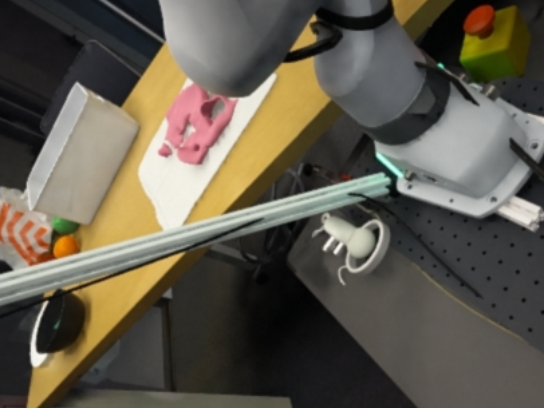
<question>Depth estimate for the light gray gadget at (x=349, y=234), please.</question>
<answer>644 mm.</answer>
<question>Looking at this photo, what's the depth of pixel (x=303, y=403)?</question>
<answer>1696 mm.</answer>
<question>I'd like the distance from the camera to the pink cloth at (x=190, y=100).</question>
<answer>1020 mm.</answer>
